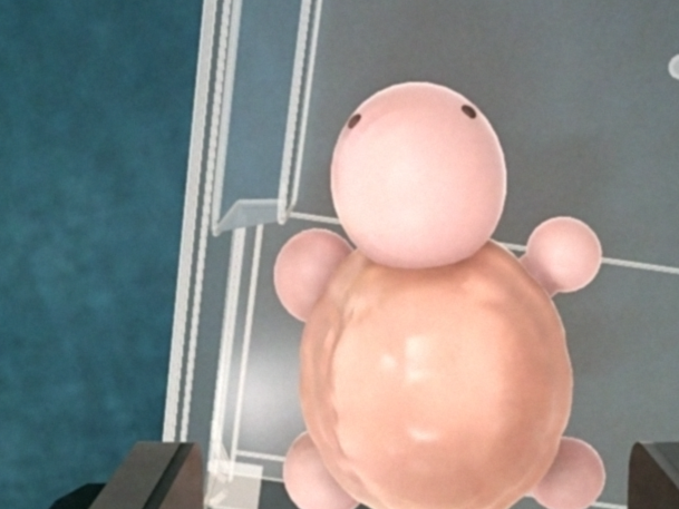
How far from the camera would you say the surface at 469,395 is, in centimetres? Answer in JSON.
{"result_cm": 16.6}
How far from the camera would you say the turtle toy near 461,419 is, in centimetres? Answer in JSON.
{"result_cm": 16.6}
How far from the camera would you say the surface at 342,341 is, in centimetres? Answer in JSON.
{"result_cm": 17.3}
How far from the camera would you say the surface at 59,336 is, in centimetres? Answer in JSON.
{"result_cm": 21.8}
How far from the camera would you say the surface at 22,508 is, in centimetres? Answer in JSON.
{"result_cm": 23.2}
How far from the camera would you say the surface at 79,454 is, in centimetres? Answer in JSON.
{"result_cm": 22.7}
